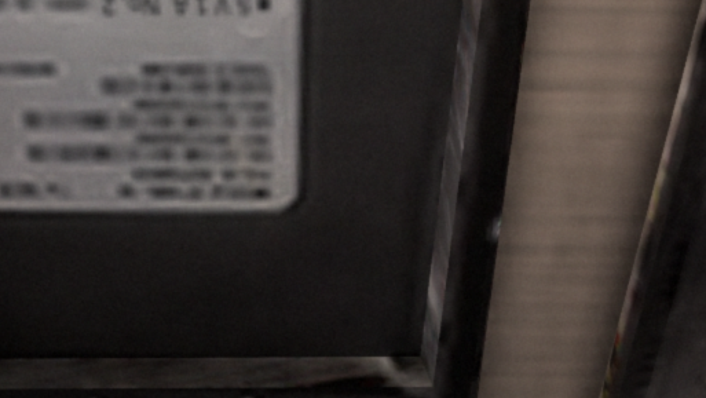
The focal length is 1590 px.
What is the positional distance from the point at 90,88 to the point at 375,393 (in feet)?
0.149

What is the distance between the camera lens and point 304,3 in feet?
0.476

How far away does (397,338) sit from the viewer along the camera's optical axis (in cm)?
17.0

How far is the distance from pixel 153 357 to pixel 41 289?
1.5 cm

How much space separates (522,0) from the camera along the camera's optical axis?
0.463ft

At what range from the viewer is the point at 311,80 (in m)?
0.150

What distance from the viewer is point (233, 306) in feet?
0.547

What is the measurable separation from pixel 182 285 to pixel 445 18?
41 mm

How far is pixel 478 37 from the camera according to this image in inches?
5.63

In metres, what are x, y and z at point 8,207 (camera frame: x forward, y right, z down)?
(0.158, -0.034, 0.001)

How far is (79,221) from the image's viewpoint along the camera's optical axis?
159mm

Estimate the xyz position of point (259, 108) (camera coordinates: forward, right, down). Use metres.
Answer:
(0.152, -0.009, -0.009)

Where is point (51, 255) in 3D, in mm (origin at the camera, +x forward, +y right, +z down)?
(162, -31, 6)

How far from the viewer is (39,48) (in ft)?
0.481

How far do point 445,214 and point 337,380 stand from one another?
0.023 m

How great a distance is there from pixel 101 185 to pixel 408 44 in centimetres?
3.4

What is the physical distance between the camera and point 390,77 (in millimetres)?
150

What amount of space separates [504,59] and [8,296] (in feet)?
0.190
